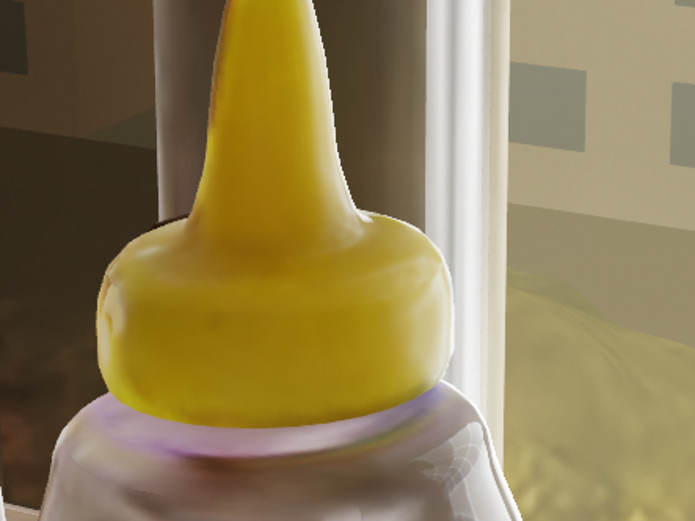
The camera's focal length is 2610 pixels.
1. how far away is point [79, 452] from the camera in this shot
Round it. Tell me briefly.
Maybe 40cm.
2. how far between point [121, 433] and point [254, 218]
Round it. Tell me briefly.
Estimated: 4cm.
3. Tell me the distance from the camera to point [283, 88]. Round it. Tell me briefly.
About 38cm from the camera.
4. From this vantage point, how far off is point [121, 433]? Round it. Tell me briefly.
Roughly 40cm from the viewpoint.
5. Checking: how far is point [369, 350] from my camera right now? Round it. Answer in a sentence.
It's roughly 38cm from the lens.
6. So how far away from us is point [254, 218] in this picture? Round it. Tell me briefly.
39cm from the camera.
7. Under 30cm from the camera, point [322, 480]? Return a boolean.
False
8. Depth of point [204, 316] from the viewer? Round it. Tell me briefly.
Roughly 38cm.
